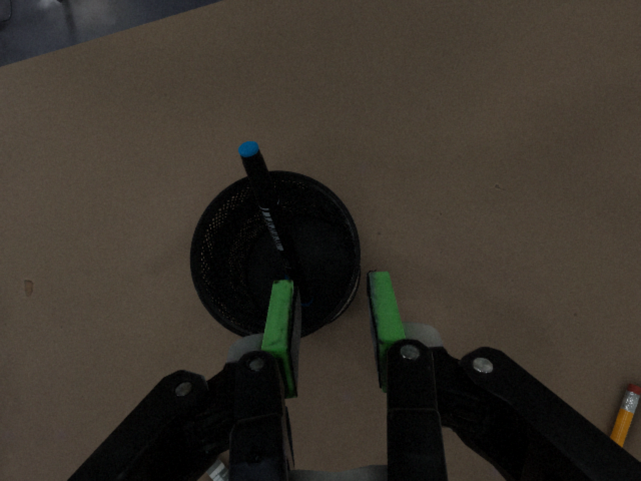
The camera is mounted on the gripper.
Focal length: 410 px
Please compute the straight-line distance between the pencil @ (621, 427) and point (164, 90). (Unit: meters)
0.391 m
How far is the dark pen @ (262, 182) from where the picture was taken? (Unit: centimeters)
19.0 cm
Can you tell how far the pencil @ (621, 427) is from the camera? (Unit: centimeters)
25.2 cm
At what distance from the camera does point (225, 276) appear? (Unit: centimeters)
24.5 cm
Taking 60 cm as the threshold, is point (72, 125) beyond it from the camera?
No
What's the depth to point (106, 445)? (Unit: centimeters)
9.8 cm
